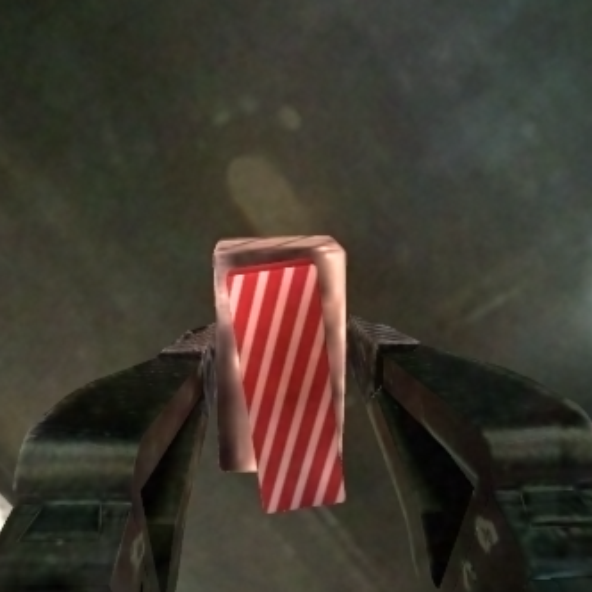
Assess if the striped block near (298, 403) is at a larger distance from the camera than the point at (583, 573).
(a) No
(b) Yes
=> b
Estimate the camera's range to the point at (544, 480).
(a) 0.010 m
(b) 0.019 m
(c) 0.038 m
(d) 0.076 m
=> d
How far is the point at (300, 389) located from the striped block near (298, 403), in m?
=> 0.004 m
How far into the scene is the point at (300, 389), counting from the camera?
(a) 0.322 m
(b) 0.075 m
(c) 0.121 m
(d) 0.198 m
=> c
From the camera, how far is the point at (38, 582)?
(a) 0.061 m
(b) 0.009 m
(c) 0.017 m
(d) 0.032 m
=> a
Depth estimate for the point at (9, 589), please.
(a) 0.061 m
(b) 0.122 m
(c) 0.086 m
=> a
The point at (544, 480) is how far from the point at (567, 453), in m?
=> 0.006 m
